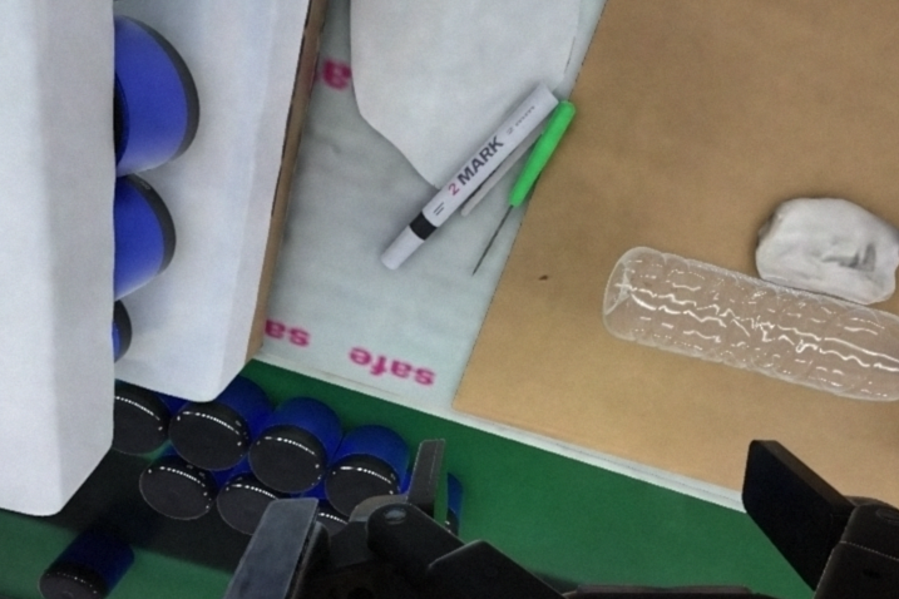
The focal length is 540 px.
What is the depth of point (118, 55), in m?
0.187
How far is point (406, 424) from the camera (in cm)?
45.2
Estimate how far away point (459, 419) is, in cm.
42.9
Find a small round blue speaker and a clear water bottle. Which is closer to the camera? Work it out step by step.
Small round blue speaker: at (167, 113), depth ~ 21.0 cm
Clear water bottle: at (705, 301), depth ~ 31.0 cm
Compare the depths: 21.0 < 31.0
Closer to the camera: small round blue speaker
